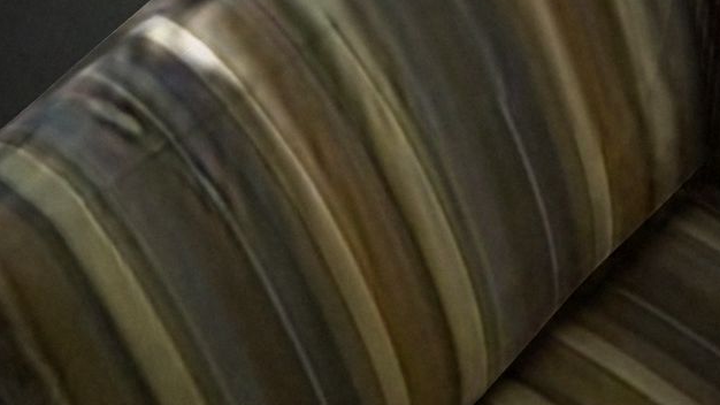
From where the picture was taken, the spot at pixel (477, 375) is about 1.62m away.
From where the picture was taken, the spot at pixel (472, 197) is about 1.55m away.
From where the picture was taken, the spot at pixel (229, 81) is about 1.45m away.
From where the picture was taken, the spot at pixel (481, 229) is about 1.57m away.
